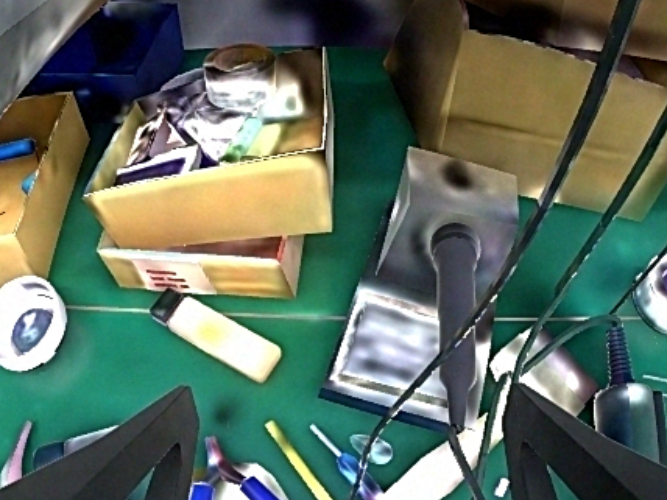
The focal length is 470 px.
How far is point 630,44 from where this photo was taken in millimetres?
304

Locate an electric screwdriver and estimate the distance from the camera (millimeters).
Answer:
(631, 419), 226 millimeters

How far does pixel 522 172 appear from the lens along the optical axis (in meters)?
0.36

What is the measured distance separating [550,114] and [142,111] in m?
0.31

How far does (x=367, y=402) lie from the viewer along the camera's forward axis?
10.24 inches

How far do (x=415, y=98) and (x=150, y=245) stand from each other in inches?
10.31

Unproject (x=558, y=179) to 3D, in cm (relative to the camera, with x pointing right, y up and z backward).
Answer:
(3.7, 1.2, -7.3)

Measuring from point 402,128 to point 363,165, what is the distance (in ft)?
0.22

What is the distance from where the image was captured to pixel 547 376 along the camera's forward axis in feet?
0.90

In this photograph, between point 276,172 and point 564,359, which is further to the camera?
point 564,359

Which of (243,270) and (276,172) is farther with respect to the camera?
(243,270)

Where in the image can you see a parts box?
[192,204]

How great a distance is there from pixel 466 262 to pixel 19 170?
402 millimetres

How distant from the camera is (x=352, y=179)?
38.2 centimetres

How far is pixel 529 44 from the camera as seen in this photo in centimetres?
27.6

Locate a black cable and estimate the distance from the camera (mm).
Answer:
(557,179), 73 mm

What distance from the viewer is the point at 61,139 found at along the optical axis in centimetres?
34.5

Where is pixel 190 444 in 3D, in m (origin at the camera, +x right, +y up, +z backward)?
(-0.036, -0.047, -0.106)

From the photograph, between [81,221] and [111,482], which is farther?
[81,221]

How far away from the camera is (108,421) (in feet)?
0.84
